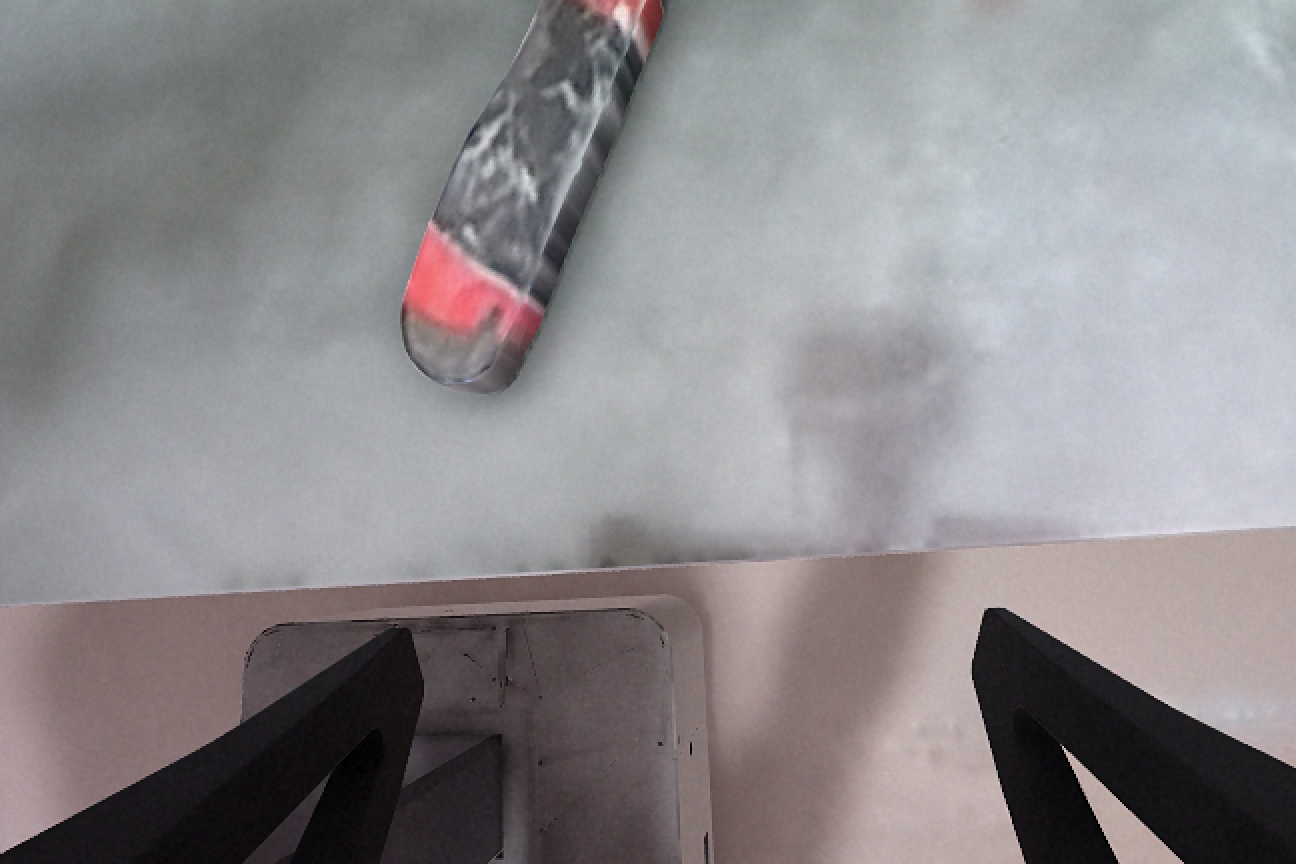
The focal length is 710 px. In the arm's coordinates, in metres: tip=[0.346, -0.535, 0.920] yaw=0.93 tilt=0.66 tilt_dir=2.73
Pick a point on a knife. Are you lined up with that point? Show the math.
Knife: pixel (491, 297)
Where the gripper would land if lowered vertically: (809, 552)
Gap right in the picture ≈ -0.074 m
Gap up in the picture ≈ 0.089 m
Picture right, in the arm's axes = (cos(yaw), sin(yaw)) = (cos(0.93), sin(0.93)) = (0.598, 0.802)
Picture up, in the arm's axes = (-sin(yaw), cos(yaw)) = (-0.802, 0.598)
Move = gap right × picture right + gap up × picture up = -0.074 × (0.598, 0.802) + 0.089 × (-0.802, 0.598) = (-0.116, -0.006) m
New position = tip + move = (0.346, -0.535) + (-0.116, -0.006) = (0.230, -0.541) m
Distance to move = √((-0.116)² + (-0.006)²) = 0.116 m
Lined up (within 0.02 m)? 0.116 ≥ 0.02, so no
